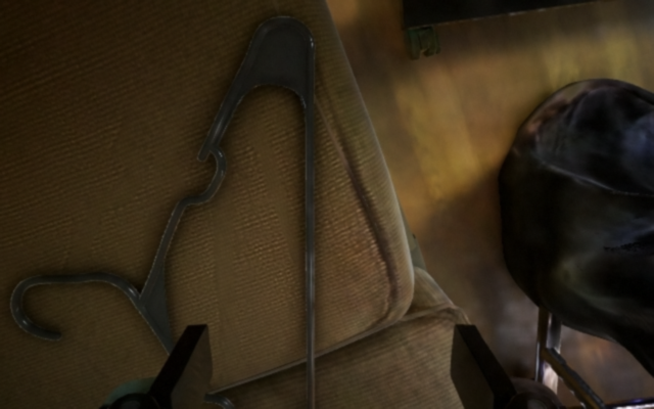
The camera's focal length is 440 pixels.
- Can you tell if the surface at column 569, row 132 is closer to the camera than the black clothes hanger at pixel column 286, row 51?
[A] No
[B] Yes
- [A] No
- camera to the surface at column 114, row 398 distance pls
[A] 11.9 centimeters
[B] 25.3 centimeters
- [A] 11.9 centimeters
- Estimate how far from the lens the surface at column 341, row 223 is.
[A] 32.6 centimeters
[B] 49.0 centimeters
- [A] 32.6 centimeters
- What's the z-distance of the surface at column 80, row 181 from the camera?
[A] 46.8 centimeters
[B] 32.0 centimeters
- [B] 32.0 centimeters
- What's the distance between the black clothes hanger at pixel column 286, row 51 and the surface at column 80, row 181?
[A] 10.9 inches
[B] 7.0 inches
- [B] 7.0 inches
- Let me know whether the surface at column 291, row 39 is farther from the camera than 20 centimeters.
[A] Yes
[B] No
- [A] Yes
